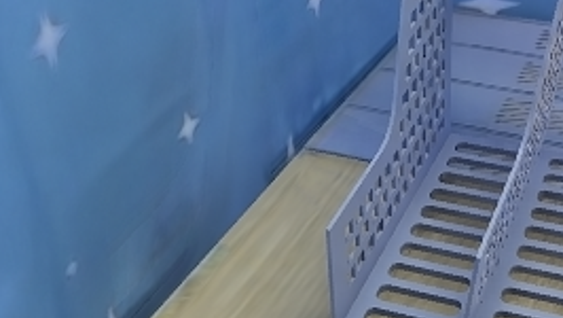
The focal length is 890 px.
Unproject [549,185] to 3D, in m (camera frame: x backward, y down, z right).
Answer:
(-0.701, 0.023, 0.215)

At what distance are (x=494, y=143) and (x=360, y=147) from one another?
115 mm

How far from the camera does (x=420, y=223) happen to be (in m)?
0.667

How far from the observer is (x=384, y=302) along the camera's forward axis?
601 millimetres

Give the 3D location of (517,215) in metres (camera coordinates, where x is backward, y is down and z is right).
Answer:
(-0.664, 0.044, 0.178)

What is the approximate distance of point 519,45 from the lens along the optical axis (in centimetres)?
91.2

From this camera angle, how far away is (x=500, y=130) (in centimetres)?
77.6

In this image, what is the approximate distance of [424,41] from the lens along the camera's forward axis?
2.119 feet

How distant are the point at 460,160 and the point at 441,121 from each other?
3.6cm

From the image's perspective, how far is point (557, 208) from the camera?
2.182ft

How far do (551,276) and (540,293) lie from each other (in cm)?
2.4

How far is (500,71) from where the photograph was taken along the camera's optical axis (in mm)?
868

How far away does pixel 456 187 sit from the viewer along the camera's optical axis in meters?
0.700

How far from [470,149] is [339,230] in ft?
0.791

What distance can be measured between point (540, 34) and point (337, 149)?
0.306m

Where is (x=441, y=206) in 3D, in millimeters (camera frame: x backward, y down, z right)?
(-681, 37, 123)

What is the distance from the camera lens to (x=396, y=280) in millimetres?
617
